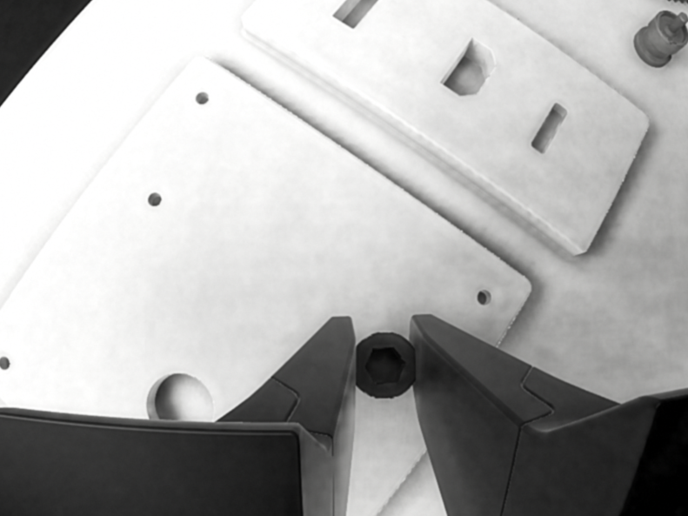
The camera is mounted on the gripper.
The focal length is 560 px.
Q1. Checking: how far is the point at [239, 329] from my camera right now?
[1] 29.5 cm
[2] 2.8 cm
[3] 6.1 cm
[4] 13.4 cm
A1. [4]

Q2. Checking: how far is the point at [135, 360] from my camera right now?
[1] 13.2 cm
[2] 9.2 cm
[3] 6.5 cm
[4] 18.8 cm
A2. [1]

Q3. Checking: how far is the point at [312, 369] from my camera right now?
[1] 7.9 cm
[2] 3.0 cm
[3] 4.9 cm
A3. [1]

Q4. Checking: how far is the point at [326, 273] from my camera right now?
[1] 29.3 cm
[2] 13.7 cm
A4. [2]

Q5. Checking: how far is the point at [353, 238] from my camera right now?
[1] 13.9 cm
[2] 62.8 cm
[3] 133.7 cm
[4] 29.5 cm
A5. [1]

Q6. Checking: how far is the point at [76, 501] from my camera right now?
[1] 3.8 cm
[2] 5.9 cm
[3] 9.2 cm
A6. [1]

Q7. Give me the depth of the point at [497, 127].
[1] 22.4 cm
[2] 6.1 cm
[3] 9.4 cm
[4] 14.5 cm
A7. [4]

